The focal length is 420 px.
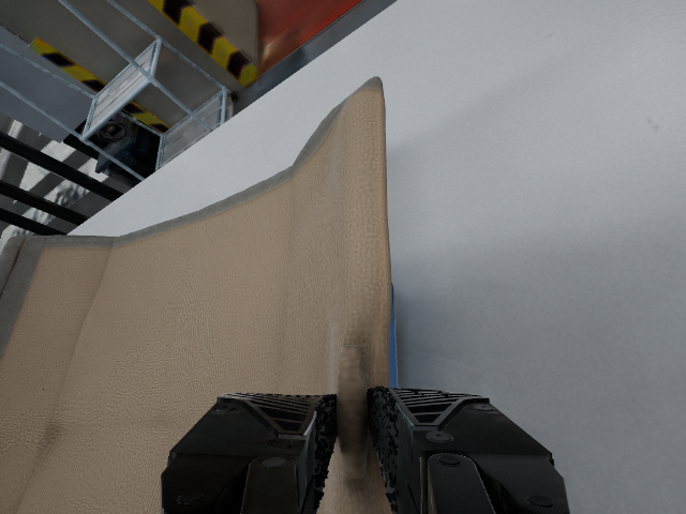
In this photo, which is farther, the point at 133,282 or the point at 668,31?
the point at 133,282

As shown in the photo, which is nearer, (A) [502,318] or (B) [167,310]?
(A) [502,318]

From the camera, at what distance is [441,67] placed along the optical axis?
14.31 inches

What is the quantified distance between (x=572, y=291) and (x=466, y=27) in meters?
0.253

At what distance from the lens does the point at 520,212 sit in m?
0.276

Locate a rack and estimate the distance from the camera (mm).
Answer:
[146, 75], 1762 mm

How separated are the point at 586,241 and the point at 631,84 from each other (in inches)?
4.30

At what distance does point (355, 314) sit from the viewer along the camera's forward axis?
0.539 ft

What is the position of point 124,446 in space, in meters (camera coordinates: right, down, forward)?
(-0.142, 0.123, 0.273)

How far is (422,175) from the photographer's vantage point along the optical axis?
0.333 metres

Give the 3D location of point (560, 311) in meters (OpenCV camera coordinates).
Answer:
(0.125, 0.031, 0.241)

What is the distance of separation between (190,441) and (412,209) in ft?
0.886

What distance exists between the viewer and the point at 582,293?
23.8 cm

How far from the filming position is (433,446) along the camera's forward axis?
7.7 cm

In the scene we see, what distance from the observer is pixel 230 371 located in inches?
10.18

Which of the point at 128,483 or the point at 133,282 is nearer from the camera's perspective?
the point at 128,483

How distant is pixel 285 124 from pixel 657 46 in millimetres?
331

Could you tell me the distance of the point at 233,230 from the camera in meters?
0.314
